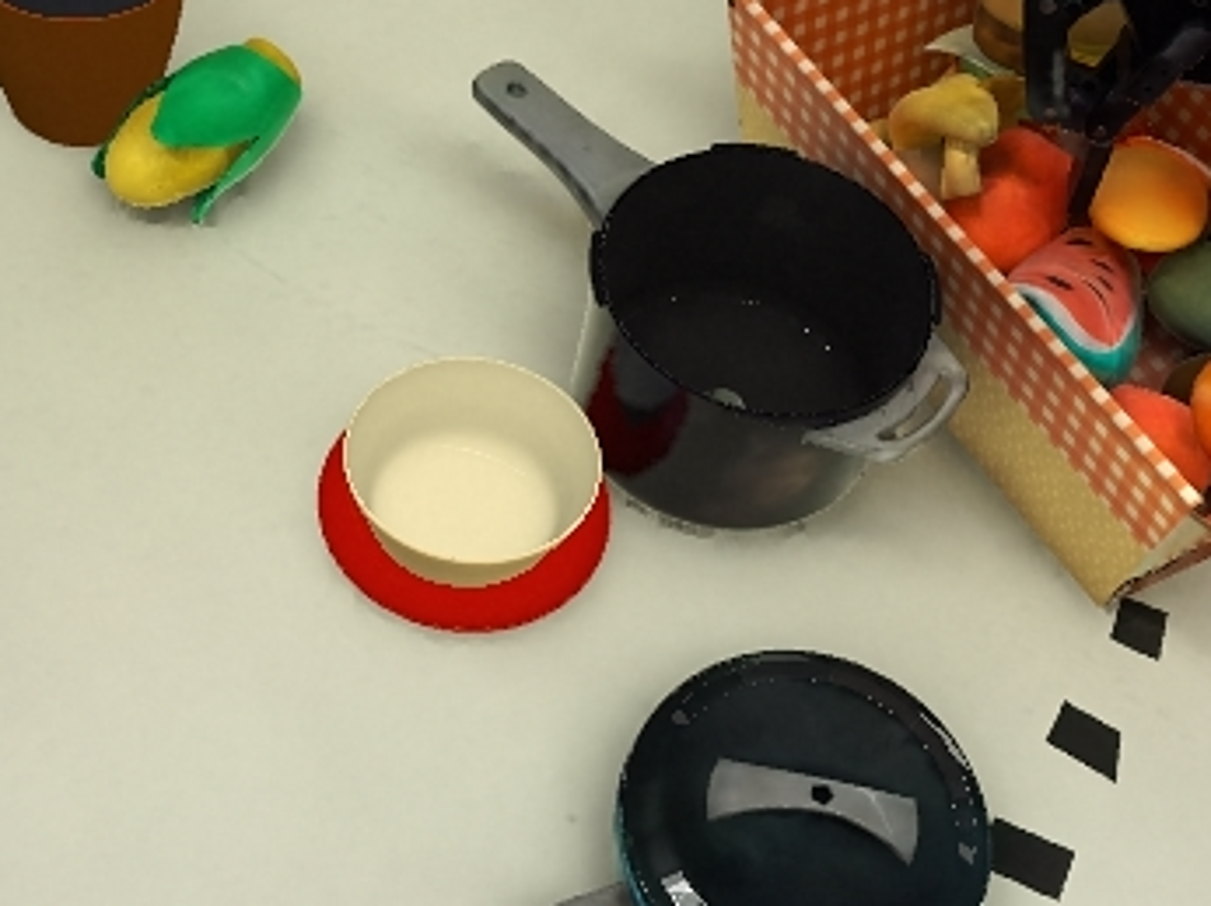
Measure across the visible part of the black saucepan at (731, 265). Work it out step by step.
True size ≈ 11.4 cm
Endpoints: (584, 313), (892, 213)
Size in the image = √((892 - 584)² + (313 - 213)²) = 324 px
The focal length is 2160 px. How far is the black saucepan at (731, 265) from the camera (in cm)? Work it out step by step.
Distance from the camera = focal length × true size / size in the image = 2160 × 11.4 / 324 = 76.0 cm
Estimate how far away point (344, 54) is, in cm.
84.4
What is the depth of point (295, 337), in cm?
75.4
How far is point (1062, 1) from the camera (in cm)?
70.0
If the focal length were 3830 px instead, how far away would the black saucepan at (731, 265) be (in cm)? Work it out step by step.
Distance from the camera = focal length × true size / size in the image = 3830 × 11.4 / 324 = 134.8 cm
